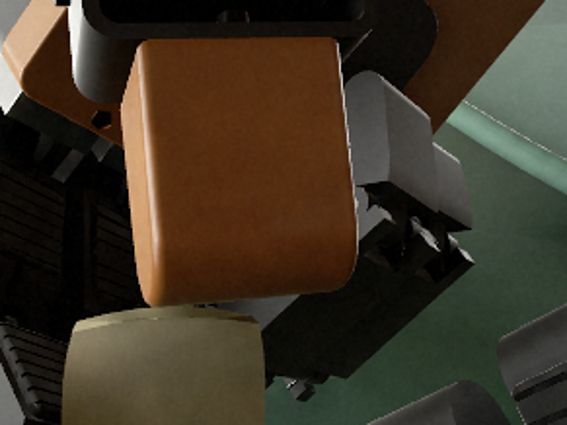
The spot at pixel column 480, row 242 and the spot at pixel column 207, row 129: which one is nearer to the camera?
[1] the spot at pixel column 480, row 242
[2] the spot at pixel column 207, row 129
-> [2] the spot at pixel column 207, row 129
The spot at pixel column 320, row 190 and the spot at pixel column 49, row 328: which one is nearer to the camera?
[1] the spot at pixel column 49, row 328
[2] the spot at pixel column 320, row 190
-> [2] the spot at pixel column 320, row 190
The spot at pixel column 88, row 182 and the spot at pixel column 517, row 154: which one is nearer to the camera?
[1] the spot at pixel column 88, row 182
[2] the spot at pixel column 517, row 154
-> [1] the spot at pixel column 88, row 182
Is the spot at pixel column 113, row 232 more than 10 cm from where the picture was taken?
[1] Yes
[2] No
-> [1] Yes
